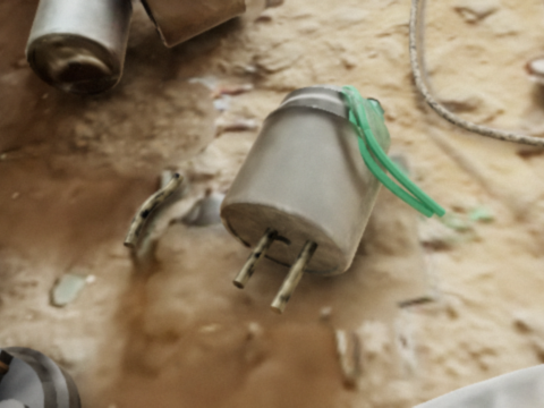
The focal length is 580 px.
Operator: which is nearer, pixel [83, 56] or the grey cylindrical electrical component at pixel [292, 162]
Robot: When pixel [83, 56] and the grey cylindrical electrical component at pixel [292, 162] are compared by distance to the camera, the closer is the grey cylindrical electrical component at pixel [292, 162].
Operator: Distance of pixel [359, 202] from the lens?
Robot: The distance from the camera to pixel [359, 202] is 23.6cm.
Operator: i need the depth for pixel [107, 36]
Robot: Along the camera's viewing axis, pixel [107, 36] is 32.8cm out.
